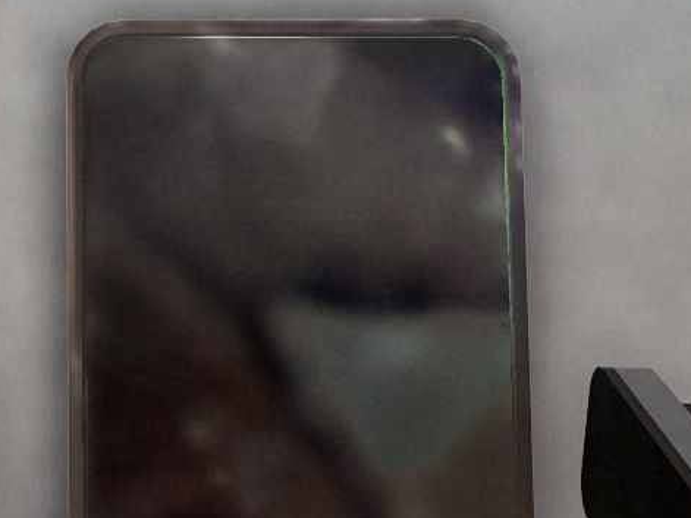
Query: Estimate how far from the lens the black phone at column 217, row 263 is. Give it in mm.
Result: Roughly 171 millimetres.
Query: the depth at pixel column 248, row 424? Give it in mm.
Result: Roughly 171 millimetres.
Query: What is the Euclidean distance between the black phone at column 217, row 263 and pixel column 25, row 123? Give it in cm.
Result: Roughly 4.3 centimetres.
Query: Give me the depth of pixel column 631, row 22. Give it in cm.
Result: Roughly 18.6 centimetres.
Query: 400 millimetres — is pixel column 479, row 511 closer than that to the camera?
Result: Yes.
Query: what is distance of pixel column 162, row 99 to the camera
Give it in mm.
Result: Roughly 171 millimetres.
